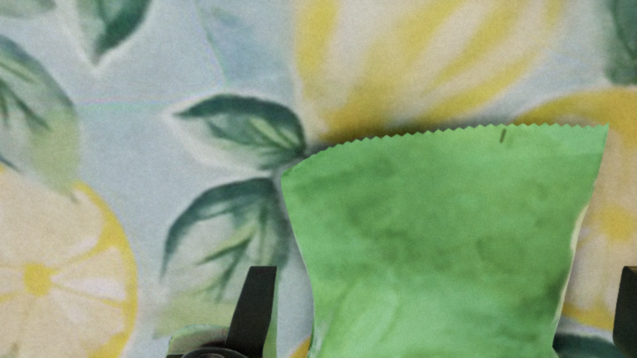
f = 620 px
depth at the green sachet at 498,247 (inches)	6.7
depth at pixel 328,261 (inches)	7.0
pixel 123,70 depth (inches)	6.7
